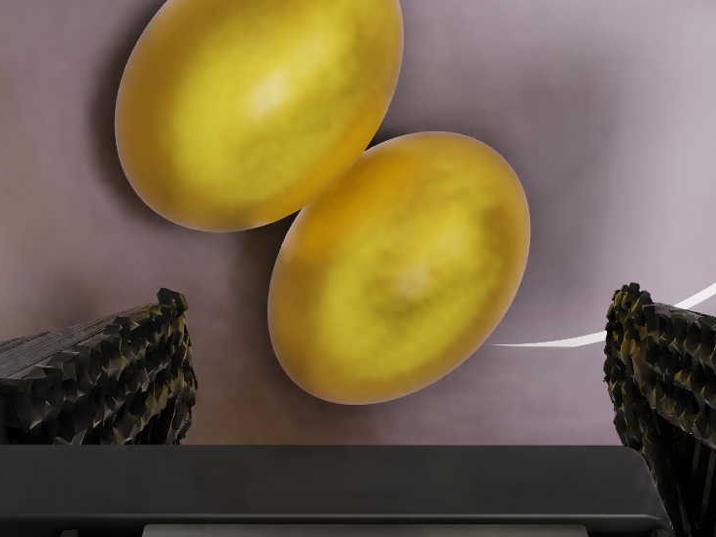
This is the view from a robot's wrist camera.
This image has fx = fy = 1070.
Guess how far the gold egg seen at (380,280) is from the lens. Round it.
7 inches
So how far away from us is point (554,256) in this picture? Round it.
9 inches
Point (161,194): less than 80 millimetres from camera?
no
